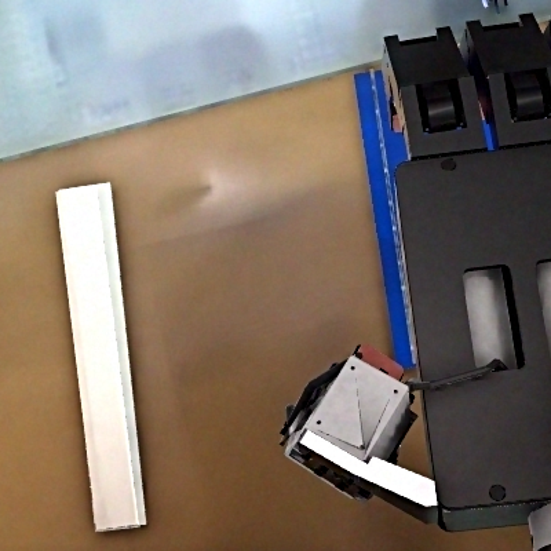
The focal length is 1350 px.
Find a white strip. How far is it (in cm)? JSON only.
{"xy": [91, 358], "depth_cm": 70.7}
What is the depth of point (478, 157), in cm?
49.5
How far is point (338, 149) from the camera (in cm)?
70.9
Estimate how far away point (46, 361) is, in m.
0.716
